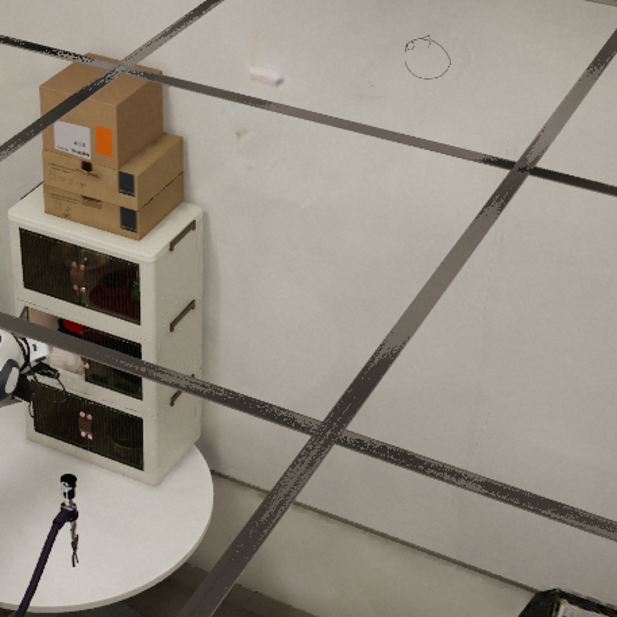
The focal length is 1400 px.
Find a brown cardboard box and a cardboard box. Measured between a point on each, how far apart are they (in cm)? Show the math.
Brown cardboard box: at (114, 218), depth ≈ 379.1 cm
Cardboard box: at (97, 178), depth ≈ 374.5 cm
Gap across the image ≈ 11.0 cm
Depth gap = 379.1 - 374.5 = 4.6 cm
Total distance = sqrt(gap across the image^2 + depth gap^2) = sqrt(11.0^2 + 4.6^2) = 11.9 cm
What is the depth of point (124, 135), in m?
3.676
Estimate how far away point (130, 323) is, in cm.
389.7
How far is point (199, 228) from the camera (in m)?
3.943
